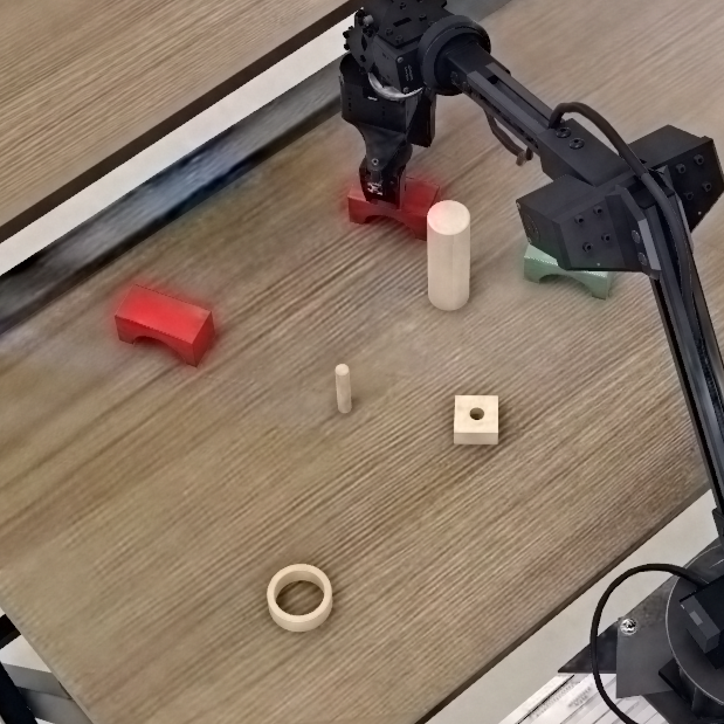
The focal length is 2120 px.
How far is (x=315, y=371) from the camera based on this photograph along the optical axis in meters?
1.454

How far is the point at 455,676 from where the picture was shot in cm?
132.9

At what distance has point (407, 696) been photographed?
132.3cm

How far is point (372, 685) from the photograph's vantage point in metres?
1.328

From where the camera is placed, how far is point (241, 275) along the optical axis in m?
1.499

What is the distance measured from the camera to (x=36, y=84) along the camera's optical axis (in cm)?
142.5

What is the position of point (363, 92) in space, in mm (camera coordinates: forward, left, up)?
(1398, -1, 178)

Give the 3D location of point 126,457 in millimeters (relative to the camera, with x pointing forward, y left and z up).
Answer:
(1422, 156, -63)

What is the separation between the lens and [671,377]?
1.442 metres

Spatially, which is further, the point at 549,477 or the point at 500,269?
the point at 500,269

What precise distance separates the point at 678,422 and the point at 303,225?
0.307 m

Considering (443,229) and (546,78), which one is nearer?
(443,229)

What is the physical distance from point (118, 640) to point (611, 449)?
34.4cm

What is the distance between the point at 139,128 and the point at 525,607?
1.318 feet

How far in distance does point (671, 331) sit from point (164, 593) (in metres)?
0.399

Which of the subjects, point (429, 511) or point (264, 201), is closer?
point (429, 511)

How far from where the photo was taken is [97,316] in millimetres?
1484

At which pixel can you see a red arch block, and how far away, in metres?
[183, 335], 1.437 metres
